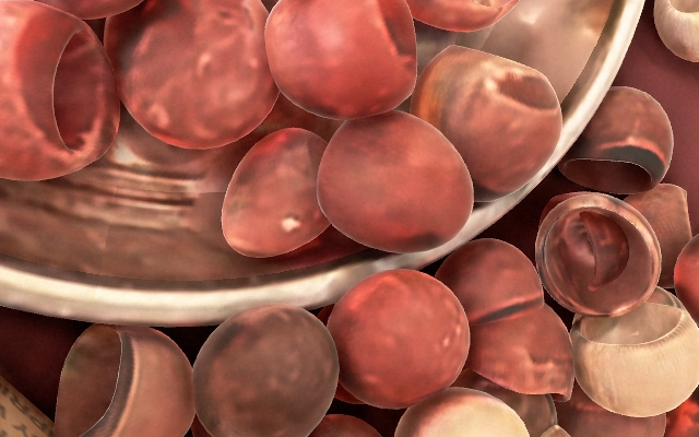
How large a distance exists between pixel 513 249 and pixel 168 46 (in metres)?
0.099

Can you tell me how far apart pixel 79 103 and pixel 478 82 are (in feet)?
0.305

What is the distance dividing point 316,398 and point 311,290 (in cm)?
2.7

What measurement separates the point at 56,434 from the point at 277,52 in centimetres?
10.1

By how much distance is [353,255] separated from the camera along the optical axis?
0.174m

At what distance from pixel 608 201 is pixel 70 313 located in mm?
130

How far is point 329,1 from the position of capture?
15.0 centimetres

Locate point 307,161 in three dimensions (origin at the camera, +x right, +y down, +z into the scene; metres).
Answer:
(-0.010, -0.014, 0.169)

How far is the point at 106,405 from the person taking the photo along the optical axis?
0.569 ft

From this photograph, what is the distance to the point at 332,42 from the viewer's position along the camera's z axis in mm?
148

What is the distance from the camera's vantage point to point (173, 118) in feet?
0.509

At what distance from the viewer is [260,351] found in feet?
0.489

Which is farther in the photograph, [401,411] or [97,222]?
[401,411]

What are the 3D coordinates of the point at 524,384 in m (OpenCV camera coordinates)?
(0.042, 0.040, 0.172)

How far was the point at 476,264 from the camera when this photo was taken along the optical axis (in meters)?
0.181

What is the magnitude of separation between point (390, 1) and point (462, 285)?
72mm

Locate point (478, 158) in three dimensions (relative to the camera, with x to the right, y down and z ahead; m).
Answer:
(0.031, -0.014, 0.169)

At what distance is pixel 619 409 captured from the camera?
17.8 cm

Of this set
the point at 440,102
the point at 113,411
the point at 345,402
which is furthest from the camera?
the point at 345,402

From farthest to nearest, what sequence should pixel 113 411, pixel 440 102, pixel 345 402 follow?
1. pixel 345 402
2. pixel 440 102
3. pixel 113 411

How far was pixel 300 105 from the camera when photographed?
16.2 centimetres

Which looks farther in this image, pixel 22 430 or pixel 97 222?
pixel 97 222
